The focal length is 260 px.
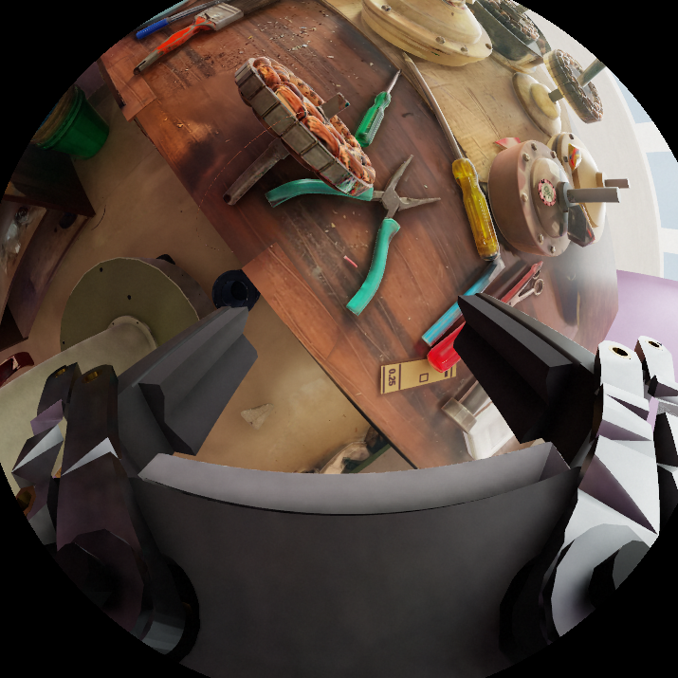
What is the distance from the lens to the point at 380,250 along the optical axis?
21.2cm

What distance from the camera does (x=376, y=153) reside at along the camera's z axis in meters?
0.20

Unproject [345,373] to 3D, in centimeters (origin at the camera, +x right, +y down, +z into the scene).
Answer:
(0.7, 3.4, 25.2)

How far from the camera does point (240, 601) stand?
0.01 meters

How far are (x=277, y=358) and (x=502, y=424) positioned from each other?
0.86 meters

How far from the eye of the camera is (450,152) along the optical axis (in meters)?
0.21

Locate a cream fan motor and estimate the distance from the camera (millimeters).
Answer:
(448, 61), 152 millimeters

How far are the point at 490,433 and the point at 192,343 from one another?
39.3 cm

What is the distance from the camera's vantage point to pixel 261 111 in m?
0.08

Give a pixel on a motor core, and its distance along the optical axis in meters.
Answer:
(330,151), 0.104 meters

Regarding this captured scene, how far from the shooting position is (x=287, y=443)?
1.14 m

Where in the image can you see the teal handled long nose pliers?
[286,192]

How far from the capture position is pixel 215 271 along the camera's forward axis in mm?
869

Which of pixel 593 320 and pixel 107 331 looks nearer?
pixel 593 320

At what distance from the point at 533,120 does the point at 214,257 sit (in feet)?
3.30

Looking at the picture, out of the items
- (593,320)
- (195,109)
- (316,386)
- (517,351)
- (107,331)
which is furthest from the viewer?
(316,386)

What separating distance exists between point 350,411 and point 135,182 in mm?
1407

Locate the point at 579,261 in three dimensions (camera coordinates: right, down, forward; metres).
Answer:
(0.442, -0.141, 0.305)

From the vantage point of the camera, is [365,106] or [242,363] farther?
[365,106]

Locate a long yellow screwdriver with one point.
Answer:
(483, 219)

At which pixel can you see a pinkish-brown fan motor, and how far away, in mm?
[551,210], 179 mm

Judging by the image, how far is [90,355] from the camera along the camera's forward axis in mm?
323
